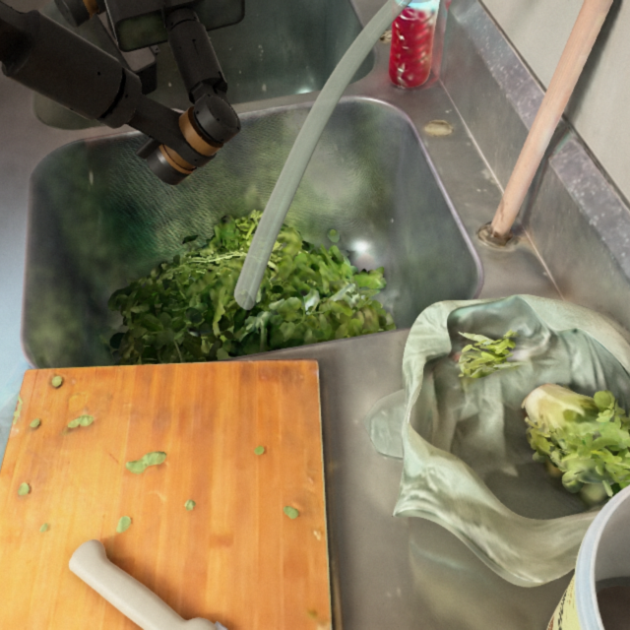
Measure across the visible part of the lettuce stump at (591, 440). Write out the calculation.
Physical span ≈ 7.6 cm
Edge pixels: (585, 483), (598, 392)
Span in pixels = √((598 - 585)² + (483 - 392)²) = 92 px
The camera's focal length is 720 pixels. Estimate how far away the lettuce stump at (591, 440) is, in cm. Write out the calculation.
Depth = focal length × physical span / span in pixels = 720 × 7.6 / 92 = 59.5 cm
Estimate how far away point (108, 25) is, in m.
1.086
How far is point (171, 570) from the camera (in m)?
0.589
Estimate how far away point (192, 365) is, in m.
0.714
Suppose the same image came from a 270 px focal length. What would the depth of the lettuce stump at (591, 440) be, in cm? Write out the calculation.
Depth = focal length × physical span / span in pixels = 270 × 7.6 / 92 = 22.3 cm
